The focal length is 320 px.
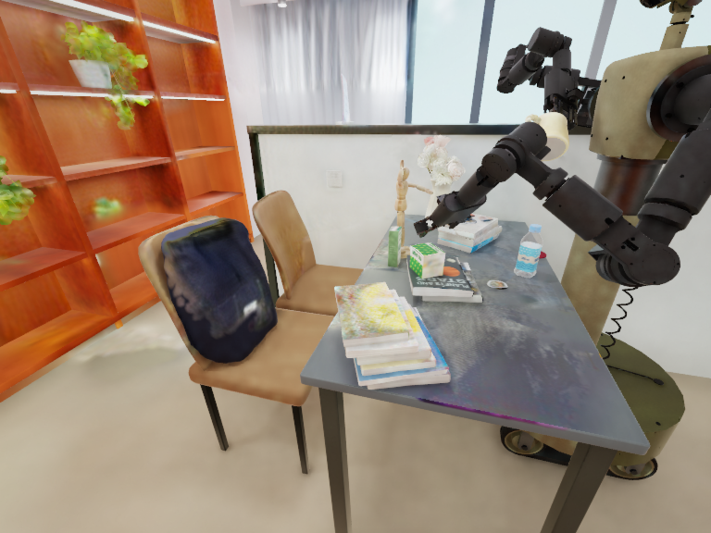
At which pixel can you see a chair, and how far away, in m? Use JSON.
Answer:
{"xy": [268, 378], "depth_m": 1.061}

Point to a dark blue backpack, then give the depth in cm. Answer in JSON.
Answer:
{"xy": [230, 280], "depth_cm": 111.3}

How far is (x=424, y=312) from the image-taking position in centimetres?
86.0

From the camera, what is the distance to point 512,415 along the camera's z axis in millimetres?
570

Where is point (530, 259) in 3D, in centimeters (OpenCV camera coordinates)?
(53.9, -2.1, 99.2)

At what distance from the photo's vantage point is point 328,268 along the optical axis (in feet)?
5.846

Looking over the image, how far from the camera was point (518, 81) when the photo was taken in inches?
43.90

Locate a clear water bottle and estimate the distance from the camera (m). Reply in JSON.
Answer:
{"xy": [525, 262], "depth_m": 1.005}

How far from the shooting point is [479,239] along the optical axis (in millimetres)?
1206

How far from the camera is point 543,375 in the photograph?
65.2 cm

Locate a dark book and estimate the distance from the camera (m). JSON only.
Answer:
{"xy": [453, 272], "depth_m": 0.968}

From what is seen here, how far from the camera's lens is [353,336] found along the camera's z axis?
596 mm

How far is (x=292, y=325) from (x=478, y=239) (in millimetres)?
806

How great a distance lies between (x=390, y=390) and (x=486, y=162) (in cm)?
45.9

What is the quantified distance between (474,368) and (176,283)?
0.881 metres

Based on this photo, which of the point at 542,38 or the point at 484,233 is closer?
the point at 542,38

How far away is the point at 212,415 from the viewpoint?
3.998 feet

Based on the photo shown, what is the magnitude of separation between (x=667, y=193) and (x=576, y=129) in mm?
1002

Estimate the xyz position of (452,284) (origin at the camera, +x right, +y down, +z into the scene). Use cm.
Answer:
(27.0, 5.0, 89.5)

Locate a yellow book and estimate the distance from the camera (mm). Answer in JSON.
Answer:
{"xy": [361, 312], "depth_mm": 668}

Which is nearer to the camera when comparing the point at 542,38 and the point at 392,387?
the point at 392,387

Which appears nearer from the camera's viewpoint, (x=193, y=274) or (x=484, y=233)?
(x=193, y=274)

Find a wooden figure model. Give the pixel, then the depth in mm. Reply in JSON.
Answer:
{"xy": [403, 206], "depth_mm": 1101}
